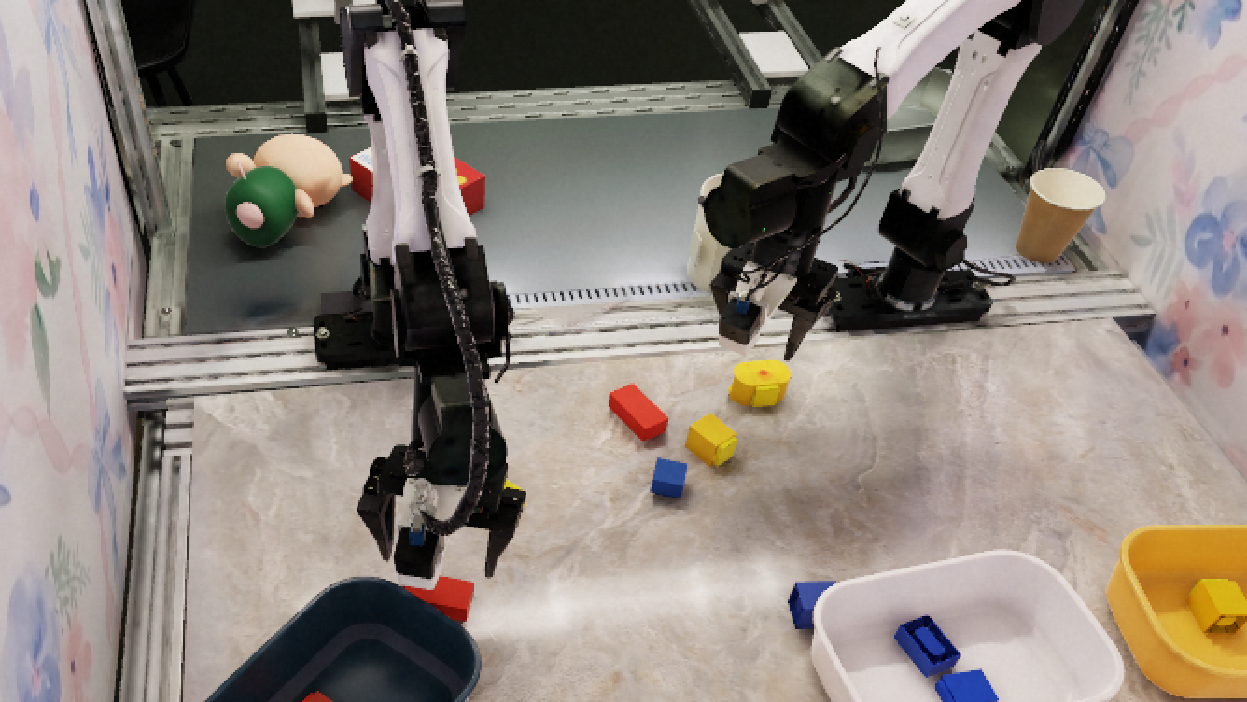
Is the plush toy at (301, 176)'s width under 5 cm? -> Nope.
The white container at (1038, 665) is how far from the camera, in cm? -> 98.8 cm.
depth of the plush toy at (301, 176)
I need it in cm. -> 134.5 cm.
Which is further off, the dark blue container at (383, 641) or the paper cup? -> The paper cup.
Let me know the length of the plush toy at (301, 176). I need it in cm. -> 15.5 cm.
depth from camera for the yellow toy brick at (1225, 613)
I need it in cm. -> 99.3 cm.
